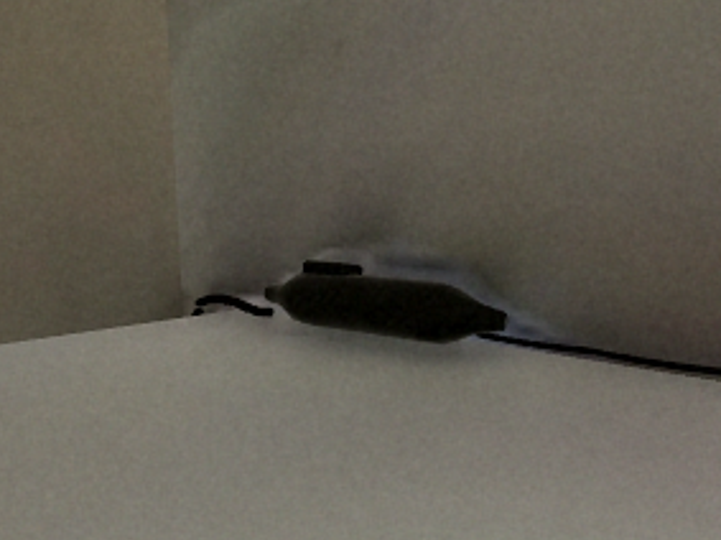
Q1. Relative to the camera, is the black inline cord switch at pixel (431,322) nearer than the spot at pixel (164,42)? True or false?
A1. true

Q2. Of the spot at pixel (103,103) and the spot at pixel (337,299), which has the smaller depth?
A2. The spot at pixel (337,299), I think.

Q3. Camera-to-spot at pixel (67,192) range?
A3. Roughly 348mm.

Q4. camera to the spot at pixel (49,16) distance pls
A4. Somewhere near 340mm.

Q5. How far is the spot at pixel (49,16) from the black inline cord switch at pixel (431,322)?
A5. They're about 170mm apart.

